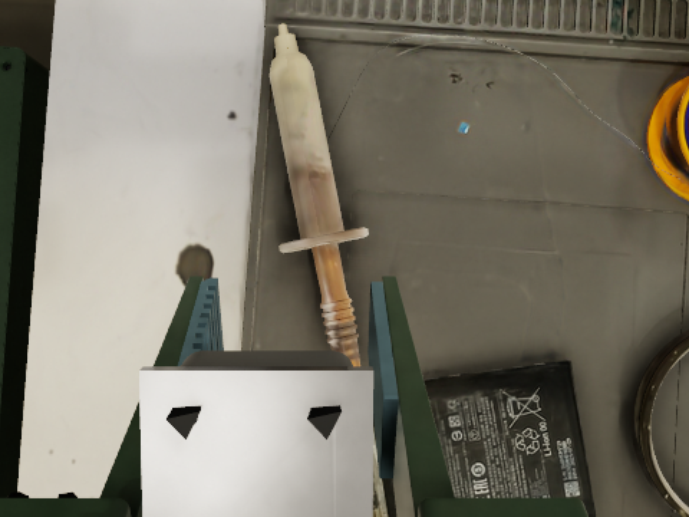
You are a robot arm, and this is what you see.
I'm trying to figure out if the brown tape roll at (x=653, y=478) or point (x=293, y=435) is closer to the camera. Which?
Point (x=293, y=435).

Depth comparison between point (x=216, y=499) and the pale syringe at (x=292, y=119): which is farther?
The pale syringe at (x=292, y=119).

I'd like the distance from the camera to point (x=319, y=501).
3.4 in.

